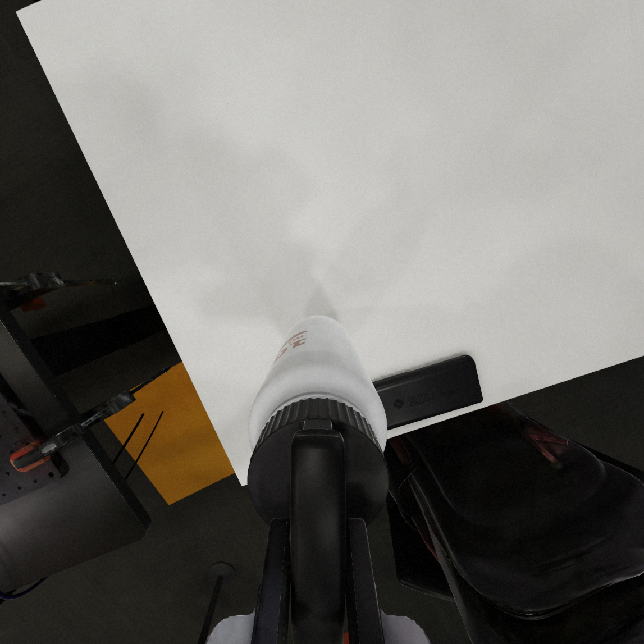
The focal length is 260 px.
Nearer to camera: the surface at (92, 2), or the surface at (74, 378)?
Of the surface at (92, 2) and the surface at (74, 378), the one in front from the camera's view is the surface at (92, 2).
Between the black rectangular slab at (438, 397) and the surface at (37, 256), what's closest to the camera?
Between the black rectangular slab at (438, 397) and the surface at (37, 256), the one that comes first in depth is the black rectangular slab at (438, 397).
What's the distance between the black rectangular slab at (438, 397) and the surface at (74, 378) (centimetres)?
Straight-line distance, the black rectangular slab at (438, 397) to the surface at (74, 378): 151.0 cm.
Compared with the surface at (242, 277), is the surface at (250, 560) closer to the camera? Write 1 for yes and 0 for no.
0
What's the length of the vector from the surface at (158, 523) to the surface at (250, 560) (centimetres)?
Measured in 3D, the distance from the surface at (158, 523) to the surface at (250, 560) is 52.6 cm.
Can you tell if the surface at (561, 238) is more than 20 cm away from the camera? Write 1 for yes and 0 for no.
1
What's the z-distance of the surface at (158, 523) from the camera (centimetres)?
The surface at (158, 523) appears at a camera distance of 133.6 cm.
